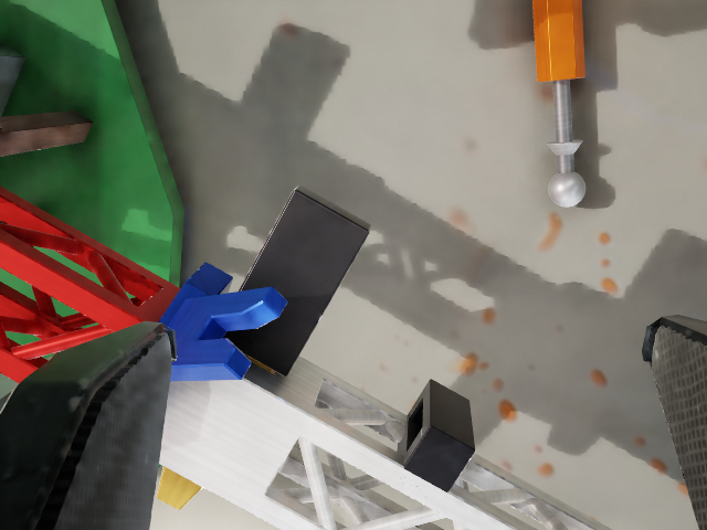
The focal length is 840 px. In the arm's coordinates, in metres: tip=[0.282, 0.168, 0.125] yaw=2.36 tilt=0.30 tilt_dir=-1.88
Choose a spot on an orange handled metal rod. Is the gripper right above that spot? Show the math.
Orange handled metal rod: pixel (558, 17)
Going straight down, the gripper lands at: (431, 204)
Error right in the image ≈ 0.029 m
Error up in the image ≈ 0.046 m
Image right, in the arm's axes = (cos(yaw), sin(yaw)) = (cos(2.36), sin(2.36)) = (-0.710, 0.704)
Image up, in the arm's axes = (-sin(yaw), cos(yaw)) = (-0.704, -0.710)
Move = error right × image right + error up × image up = 0.029 × (-0.710, 0.704) + 0.046 × (-0.704, -0.710) = (-0.053, -0.012) m
New position = tip + move = (0.282, 0.168) + (-0.053, -0.012) = (0.229, 0.156) m
Length of the move = √((-0.053)² + (-0.012)²) = 0.054 m
Lined up (within 0.02 m)? 0.054 ≥ 0.02, so no
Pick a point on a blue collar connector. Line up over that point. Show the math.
Blue collar connector: pixel (203, 324)
Going straight down, the gripper lands at: (431, 204)
Error right in the image ≈ -0.033 m
Error up in the image ≈ -0.006 m
Image right, in the arm's axes = (cos(yaw), sin(yaw)) = (cos(2.36), sin(2.36)) = (-0.710, 0.704)
Image up, in the arm's axes = (-sin(yaw), cos(yaw)) = (-0.704, -0.710)
Move = error right × image right + error up × image up = -0.033 × (-0.710, 0.704) + (-0.006) × (-0.704, -0.710) = (0.028, -0.019) m
New position = tip + move = (0.282, 0.168) + (0.028, -0.019) = (0.310, 0.149) m
Length of the move = √(0.028² + (-0.019)²) = 0.034 m
Lined up to begin with (within 0.02 m)? 0.034 ≥ 0.02, so no
